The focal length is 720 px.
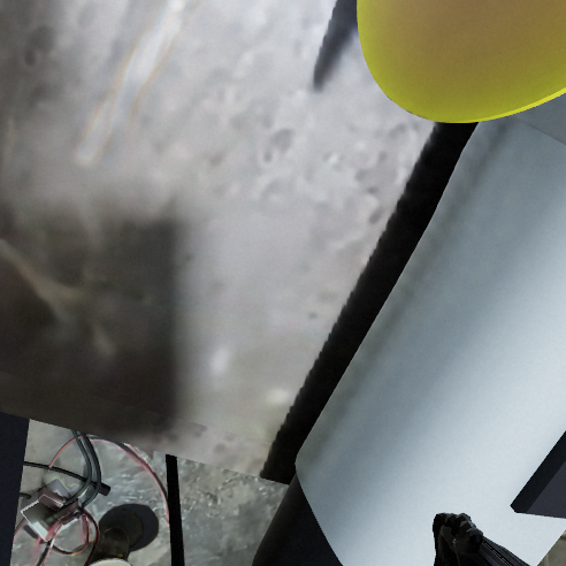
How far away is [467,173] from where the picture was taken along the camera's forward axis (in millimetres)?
191

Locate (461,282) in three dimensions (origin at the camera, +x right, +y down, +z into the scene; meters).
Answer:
(0.043, -0.001, 0.186)

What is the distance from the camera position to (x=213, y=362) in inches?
9.04

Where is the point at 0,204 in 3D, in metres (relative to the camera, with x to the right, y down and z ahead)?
(-0.079, -0.022, 0.189)

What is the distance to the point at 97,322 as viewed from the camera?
21.3 centimetres

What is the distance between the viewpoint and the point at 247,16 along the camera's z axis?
18.3 cm

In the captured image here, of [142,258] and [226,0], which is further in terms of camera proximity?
[142,258]

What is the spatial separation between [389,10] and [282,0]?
0.033 m

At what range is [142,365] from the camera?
224 mm

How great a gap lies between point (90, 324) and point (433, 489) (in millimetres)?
103

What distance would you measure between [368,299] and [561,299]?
0.240ft

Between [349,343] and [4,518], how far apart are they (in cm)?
27.0

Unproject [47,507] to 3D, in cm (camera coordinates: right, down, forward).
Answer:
(-42.4, 40.3, 127.9)

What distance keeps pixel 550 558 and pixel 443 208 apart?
1.683m

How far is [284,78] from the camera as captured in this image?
0.193 m

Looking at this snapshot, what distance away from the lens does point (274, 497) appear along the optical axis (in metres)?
1.435

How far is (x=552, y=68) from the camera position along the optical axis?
0.123 metres

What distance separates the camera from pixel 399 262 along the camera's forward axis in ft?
0.750

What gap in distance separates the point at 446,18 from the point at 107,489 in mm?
1298

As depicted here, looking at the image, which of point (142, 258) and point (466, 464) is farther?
point (142, 258)
